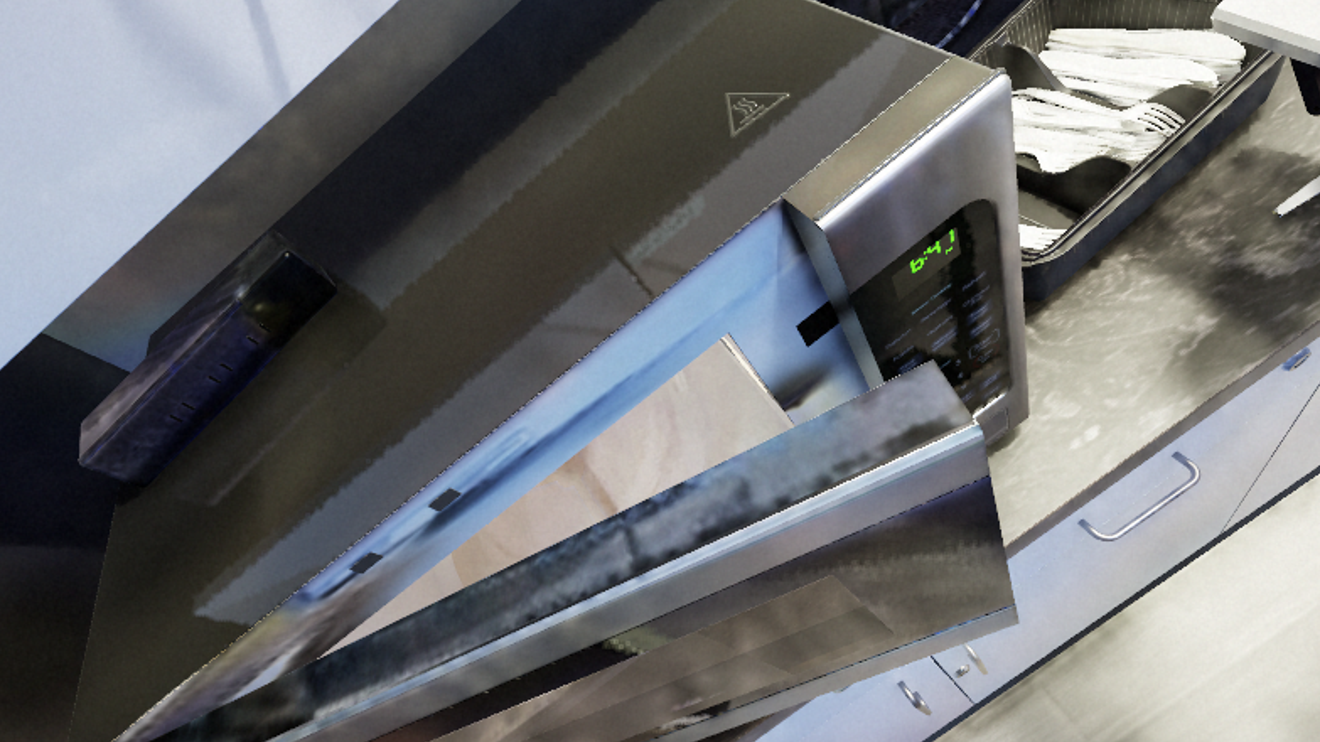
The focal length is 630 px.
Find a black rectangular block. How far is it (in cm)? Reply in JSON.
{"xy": [240, 321], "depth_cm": 43.6}
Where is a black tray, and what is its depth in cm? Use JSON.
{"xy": [1133, 188], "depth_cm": 49.2}
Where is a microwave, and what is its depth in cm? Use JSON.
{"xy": [238, 707], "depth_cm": 30.3}
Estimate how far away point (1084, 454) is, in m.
0.489
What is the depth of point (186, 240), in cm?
65.4
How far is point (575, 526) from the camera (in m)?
0.630
